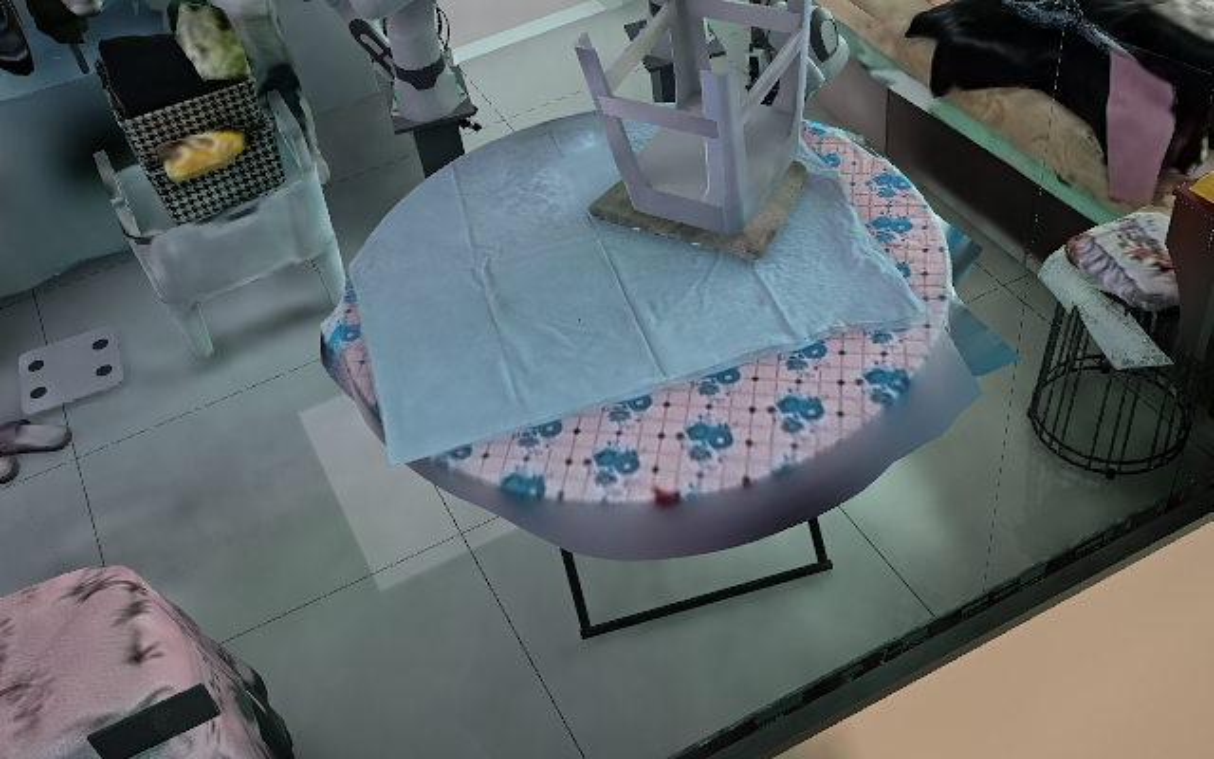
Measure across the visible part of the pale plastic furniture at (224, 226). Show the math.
Physical size ≈ 51.5 cm
Edge pixels: (138, 261), (322, 187)
Apparent size = √((322 - 138)² + (261 - 187)²) = 198 px
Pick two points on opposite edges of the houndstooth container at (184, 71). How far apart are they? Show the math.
Physical size ≈ 36.4 cm
Edge pixels: (111, 109), (244, 52)
Apparent size = √((244 - 111)² + (109 - 52)²) = 145 px
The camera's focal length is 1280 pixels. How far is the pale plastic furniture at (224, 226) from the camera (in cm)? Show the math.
Distance from the camera = focal length · physical size / apparent size = 1280 · 51.5 / 198 = 332.9 cm
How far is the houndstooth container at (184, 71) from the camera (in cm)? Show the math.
Distance from the camera = focal length · physical size / apparent size = 1280 · 36.4 / 145 = 321.3 cm
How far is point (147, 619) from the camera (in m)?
2.073
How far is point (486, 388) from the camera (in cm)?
234.1
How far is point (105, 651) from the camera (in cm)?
201.6
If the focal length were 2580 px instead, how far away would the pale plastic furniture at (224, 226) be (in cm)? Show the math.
Distance from the camera = focal length · physical size / apparent size = 2580 · 51.5 / 198 = 671.1 cm
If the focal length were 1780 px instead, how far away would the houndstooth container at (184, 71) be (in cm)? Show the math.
Distance from the camera = focal length · physical size / apparent size = 1780 · 36.4 / 145 = 446.8 cm
